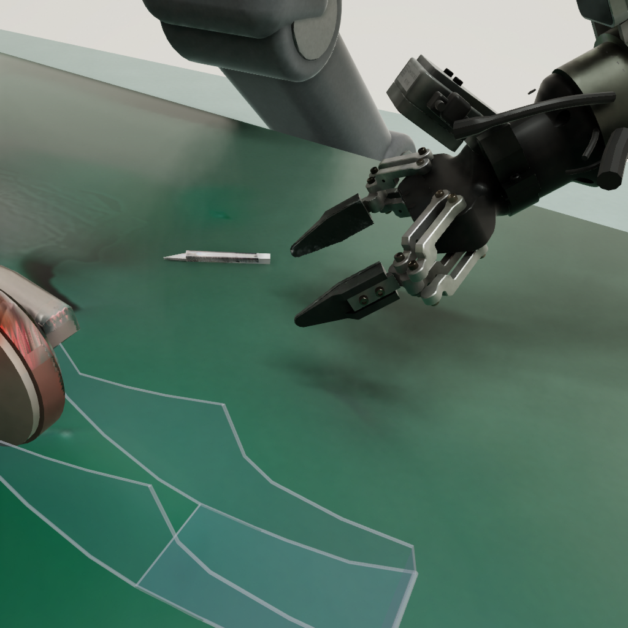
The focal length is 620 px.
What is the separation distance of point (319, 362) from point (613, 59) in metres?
0.23

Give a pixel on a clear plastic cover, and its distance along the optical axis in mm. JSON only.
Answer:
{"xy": [243, 563], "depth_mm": 271}

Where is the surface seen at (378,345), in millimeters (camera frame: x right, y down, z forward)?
(43, 21, 413)

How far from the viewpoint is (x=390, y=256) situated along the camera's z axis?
1.714ft

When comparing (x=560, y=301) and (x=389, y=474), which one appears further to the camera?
(x=560, y=301)

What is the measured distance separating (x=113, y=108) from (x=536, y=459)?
2.480ft

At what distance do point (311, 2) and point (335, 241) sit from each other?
433 mm

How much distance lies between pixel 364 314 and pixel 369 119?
0.72 metres

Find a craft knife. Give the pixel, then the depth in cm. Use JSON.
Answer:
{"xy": [255, 257], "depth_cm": 50.0}

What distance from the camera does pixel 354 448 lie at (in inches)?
13.13

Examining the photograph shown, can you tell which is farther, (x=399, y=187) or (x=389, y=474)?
(x=399, y=187)

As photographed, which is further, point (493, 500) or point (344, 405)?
point (344, 405)

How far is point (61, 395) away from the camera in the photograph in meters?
0.27

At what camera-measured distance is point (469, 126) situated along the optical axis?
301 mm

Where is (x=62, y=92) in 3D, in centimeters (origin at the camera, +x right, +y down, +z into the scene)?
(-37.4, -32.9, 92.3)

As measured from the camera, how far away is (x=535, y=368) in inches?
15.72

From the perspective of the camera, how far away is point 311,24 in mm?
751

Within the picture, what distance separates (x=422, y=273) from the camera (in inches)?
12.32

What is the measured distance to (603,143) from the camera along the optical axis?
0.32 metres
